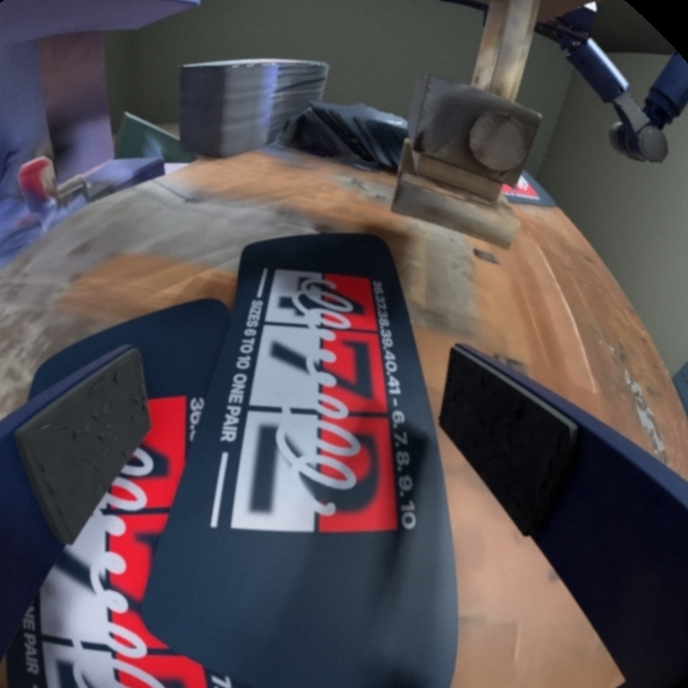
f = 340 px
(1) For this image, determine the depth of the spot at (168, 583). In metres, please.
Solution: 0.059 m
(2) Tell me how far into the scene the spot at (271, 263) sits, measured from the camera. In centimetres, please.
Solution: 15.7 cm
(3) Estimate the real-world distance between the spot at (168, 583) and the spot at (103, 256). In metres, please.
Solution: 0.175 m
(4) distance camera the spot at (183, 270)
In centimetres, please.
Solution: 15.1 cm
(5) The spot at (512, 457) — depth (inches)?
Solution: 2.4 in
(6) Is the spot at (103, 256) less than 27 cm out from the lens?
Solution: yes
